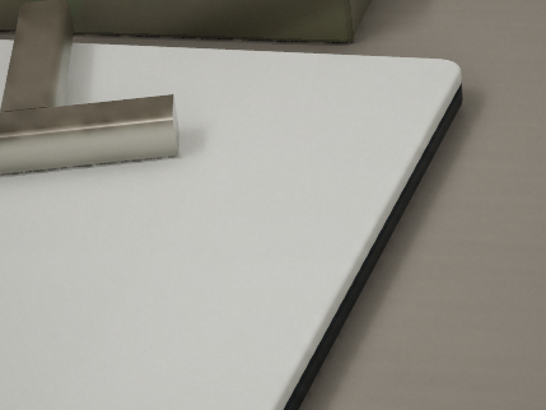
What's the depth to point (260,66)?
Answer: 18.9 in.
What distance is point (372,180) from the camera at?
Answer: 16.8 in.
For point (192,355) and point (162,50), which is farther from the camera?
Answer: Point (162,50).
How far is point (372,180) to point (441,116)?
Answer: 1.4 in.
